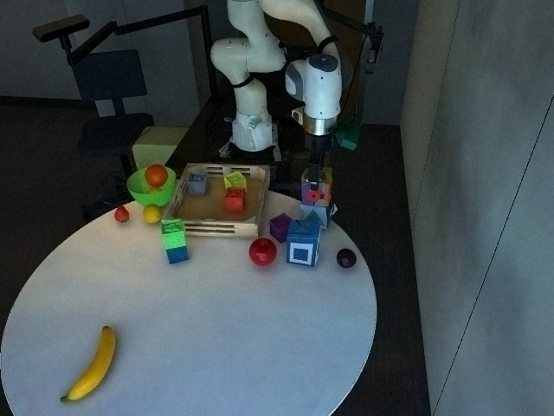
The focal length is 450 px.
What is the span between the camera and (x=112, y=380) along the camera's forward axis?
0.969 m

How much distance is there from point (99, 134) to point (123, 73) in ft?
1.328

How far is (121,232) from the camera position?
134.3cm

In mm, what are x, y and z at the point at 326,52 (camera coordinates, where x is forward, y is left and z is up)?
(1171, -129, 403)

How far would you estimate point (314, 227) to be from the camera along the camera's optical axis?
119.8cm

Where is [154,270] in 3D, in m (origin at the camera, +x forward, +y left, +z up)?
(1.217, 0.330, -0.169)

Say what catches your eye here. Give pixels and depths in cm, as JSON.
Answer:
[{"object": "red block", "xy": [234, 204], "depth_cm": 138.0}, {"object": "colourful printed cube", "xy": [321, 198], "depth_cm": 125.5}, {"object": "gray block", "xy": [198, 185], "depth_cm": 143.8}, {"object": "swivel chair", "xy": [107, 136], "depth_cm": 269.1}, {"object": "yellow banana", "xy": [100, 365], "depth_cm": 95.5}]

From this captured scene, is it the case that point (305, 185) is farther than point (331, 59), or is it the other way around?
point (305, 185)

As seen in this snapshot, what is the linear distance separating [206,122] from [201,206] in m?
0.640

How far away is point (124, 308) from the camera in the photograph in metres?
1.119

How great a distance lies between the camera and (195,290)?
1158 mm

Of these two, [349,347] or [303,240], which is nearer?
[349,347]

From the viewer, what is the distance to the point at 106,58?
8.805ft

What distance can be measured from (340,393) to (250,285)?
358 millimetres

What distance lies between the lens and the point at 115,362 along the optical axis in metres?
1.002

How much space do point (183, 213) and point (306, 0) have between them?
0.700m

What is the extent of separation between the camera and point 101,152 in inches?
101.90

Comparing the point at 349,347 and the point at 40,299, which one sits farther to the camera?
the point at 40,299
